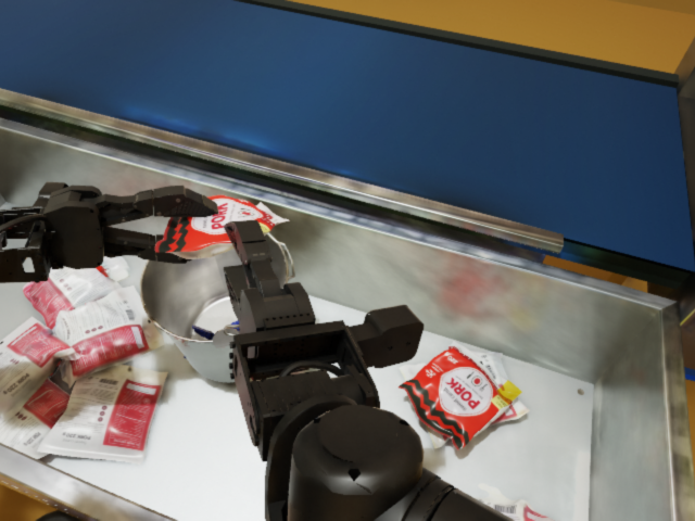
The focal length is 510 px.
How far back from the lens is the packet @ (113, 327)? 89.5 centimetres
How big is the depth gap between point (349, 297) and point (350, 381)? 54.9 centimetres
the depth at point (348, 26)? 108.5 centimetres
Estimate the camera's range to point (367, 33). 107.0 centimetres
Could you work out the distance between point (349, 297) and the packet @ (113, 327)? 42.2 centimetres
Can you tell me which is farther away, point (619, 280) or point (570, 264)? point (570, 264)
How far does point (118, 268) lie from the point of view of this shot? 100.5 centimetres
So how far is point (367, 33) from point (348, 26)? 4.9 centimetres
